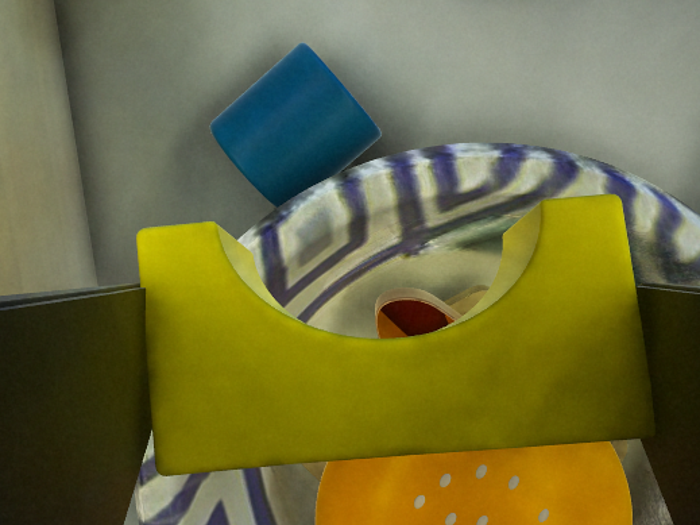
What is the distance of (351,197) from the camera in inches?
6.30

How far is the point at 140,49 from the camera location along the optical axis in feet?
0.63

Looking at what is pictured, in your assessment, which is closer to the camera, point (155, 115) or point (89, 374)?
point (89, 374)

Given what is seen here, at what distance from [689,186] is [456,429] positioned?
5.27 inches

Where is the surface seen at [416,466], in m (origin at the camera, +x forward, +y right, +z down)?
(0.166, 0.014, 0.043)

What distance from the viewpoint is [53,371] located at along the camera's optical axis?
0.07 m

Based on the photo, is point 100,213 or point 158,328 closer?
point 158,328

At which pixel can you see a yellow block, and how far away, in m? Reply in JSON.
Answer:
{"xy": [271, 400], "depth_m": 0.092}

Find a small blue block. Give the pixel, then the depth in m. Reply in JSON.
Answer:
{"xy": [292, 143], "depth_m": 0.168}

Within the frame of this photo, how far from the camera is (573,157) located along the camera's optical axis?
0.528 ft

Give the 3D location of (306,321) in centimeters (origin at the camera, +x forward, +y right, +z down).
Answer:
(19.3, -1.1, 1.5)

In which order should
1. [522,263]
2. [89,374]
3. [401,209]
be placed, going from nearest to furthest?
1. [89,374]
2. [522,263]
3. [401,209]

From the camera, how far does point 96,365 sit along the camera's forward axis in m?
0.08

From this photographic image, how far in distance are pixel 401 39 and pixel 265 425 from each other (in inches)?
4.98

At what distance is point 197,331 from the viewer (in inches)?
3.66

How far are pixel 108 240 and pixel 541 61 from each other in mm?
118

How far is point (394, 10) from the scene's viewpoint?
191 mm

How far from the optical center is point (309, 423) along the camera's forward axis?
0.301 ft
